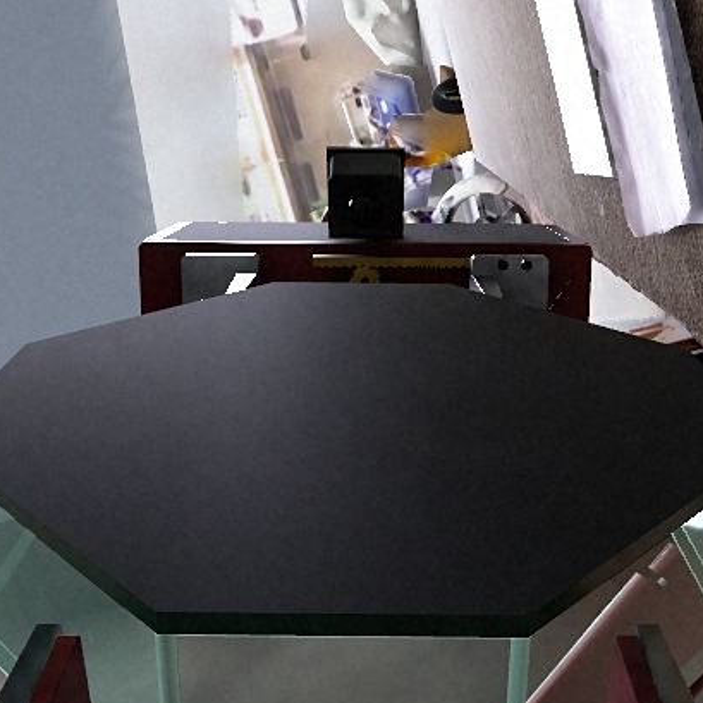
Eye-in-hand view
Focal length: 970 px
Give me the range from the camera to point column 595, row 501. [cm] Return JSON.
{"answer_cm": 15.1}

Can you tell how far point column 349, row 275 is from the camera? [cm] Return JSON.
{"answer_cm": 34.3}

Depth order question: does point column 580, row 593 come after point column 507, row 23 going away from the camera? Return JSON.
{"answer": false}

